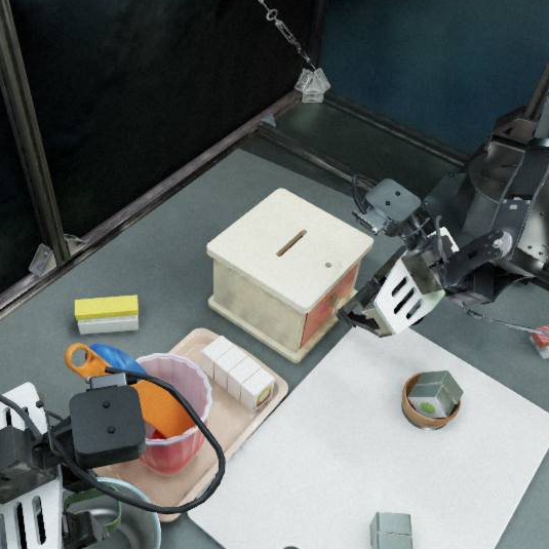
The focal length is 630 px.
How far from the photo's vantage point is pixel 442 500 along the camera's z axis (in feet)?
2.194

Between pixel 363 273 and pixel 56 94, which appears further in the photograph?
pixel 363 273

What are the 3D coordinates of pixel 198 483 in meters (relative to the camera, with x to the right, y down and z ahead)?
(-0.079, 0.218, 0.653)

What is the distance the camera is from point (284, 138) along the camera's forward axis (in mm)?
1075

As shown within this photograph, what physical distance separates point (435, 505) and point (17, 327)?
0.537m

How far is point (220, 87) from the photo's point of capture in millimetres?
993

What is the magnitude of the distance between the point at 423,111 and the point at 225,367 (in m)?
0.667

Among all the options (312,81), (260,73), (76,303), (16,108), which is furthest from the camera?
(312,81)

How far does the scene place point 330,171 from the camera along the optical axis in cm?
104.8

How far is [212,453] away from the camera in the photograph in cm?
69.1

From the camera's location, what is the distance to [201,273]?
0.876m

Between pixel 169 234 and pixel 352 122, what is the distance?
43.6 cm

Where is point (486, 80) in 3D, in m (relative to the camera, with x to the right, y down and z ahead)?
(0.348, -0.317, 1.038)

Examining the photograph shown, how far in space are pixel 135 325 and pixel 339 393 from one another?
26.6 cm

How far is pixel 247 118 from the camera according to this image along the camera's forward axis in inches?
43.96

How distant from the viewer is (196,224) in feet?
3.091

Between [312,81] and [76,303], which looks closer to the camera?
[76,303]
